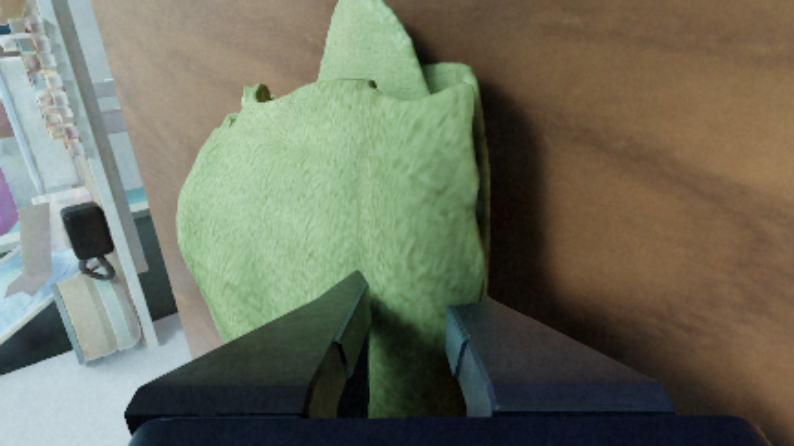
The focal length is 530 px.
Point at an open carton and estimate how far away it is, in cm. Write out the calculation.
Position in the image: (42, 214)
Edge pixels: (14, 293), (62, 190)
Size in pixels = √((62 - 14)² + (293 - 190)²) = 114 px
True size ≈ 20.9 cm
Depth = focal length · true size / size in pixels = 530 · 20.9 / 114 = 97.2 cm
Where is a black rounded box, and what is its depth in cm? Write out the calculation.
Position in the image: (88, 233)
Edge pixels: (78, 204), (104, 281)
Size in pixels = √((104 - 78)² + (281 - 204)²) = 81 px
True size ≈ 14.5 cm
Depth = focal length · true size / size in pixels = 530 · 14.5 / 81 = 94.9 cm
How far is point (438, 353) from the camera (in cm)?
10.1
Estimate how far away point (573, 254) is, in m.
0.13
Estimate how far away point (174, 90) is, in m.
0.36
